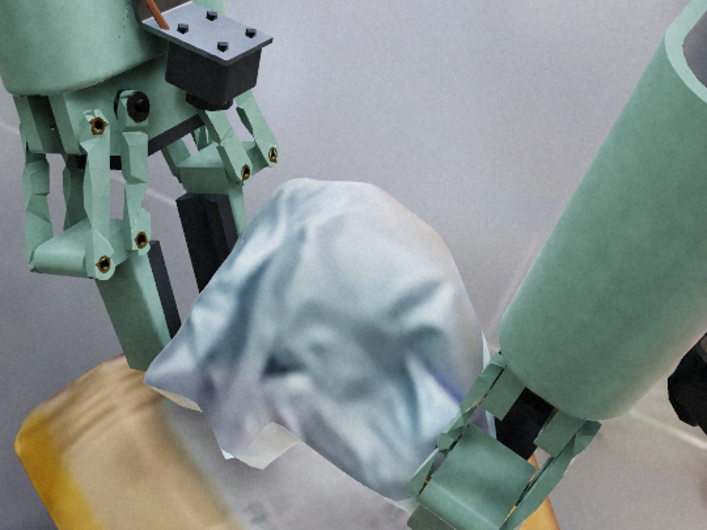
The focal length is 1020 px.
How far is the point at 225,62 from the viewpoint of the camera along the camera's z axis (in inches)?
12.69

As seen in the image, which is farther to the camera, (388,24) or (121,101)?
(388,24)

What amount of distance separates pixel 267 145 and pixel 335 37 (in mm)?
319

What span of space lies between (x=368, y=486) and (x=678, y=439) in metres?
0.263

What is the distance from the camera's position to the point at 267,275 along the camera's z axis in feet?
1.111

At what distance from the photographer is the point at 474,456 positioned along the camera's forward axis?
0.303 metres

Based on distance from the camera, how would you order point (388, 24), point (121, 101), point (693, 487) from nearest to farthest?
point (121, 101) < point (693, 487) < point (388, 24)

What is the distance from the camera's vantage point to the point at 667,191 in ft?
0.663

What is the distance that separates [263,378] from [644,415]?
285 mm

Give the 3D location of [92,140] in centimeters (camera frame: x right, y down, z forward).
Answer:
(-8.5, -4.0, 32.9)

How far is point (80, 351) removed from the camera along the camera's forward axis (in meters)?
0.531

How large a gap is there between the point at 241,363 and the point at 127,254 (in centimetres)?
5.6

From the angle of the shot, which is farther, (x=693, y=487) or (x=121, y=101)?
(x=693, y=487)

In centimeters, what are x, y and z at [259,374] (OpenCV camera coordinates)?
(-3.2, 3.7, 34.1)

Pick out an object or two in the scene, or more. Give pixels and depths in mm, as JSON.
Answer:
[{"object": "grey plastic bag", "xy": [368, 374], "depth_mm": 350}]

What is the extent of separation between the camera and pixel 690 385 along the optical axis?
0.897 ft

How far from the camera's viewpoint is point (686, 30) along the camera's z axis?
20.3cm

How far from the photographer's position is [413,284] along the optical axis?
1.115 feet
